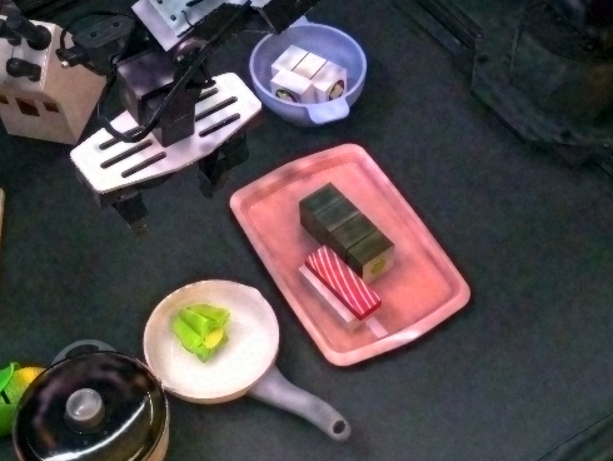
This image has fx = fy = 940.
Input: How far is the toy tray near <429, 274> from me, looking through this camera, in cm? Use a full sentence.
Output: From where the picture was taken, the toy tray near <429, 274> is about 86.7 cm away.
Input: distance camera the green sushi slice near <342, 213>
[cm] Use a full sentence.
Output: Seen from the camera, the green sushi slice near <342, 213> lies at a depth of 86.4 cm.
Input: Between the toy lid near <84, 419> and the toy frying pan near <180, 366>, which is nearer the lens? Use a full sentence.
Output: When the toy frying pan near <180, 366> and the toy lid near <84, 419> are compared by distance to the camera, the closer is the toy lid.
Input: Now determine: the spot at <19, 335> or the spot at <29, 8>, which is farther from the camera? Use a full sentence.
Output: Checking the spot at <19, 335> against the spot at <29, 8>, the farther from the camera turns out to be the spot at <29, 8>.
